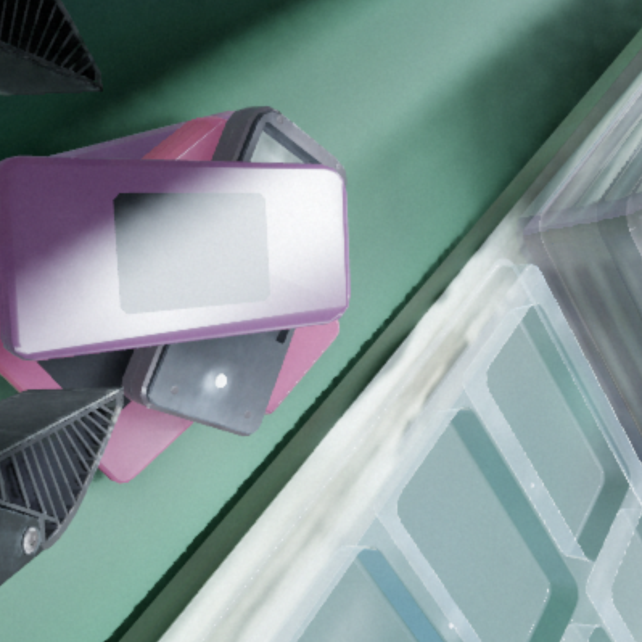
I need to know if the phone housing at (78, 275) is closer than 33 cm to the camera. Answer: yes
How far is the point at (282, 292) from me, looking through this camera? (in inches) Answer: 9 in
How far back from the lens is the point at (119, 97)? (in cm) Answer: 30 cm
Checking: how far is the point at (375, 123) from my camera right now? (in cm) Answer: 39 cm
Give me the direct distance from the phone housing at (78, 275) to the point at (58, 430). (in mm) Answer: 55 mm
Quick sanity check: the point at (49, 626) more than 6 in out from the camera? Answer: yes
